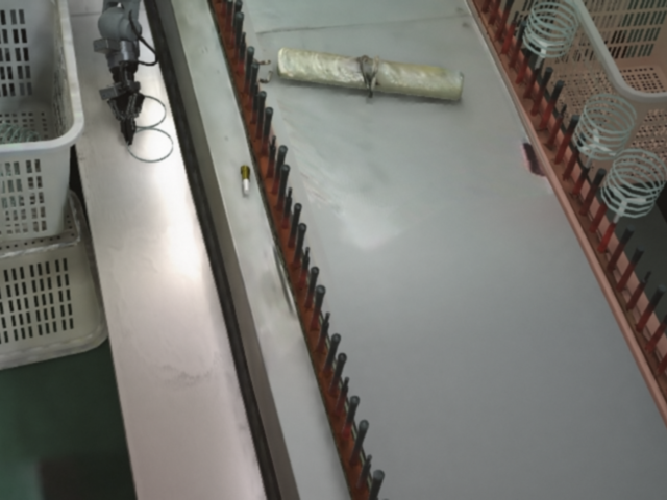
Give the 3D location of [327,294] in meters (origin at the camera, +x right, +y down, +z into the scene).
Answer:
(-0.012, 0.091, 2.463)

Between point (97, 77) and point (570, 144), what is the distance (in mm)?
1262

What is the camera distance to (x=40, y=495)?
3.055 m

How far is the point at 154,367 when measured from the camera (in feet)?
8.300

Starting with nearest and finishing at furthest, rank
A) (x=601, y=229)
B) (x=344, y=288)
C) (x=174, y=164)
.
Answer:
(x=344, y=288), (x=601, y=229), (x=174, y=164)

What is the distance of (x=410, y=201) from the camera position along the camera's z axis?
104.19 inches

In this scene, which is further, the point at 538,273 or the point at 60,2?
the point at 60,2

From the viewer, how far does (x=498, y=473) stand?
225.8cm

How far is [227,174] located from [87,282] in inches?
28.97

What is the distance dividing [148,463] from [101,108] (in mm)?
989

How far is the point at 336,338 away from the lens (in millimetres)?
2217

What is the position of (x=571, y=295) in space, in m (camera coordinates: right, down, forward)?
(0.505, 0.096, 2.542)

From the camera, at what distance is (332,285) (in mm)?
2478

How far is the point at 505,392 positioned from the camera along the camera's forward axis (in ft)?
7.781

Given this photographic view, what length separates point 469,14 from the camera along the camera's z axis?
10.042ft

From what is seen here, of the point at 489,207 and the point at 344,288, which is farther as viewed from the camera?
the point at 489,207

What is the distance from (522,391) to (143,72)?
1.325 m
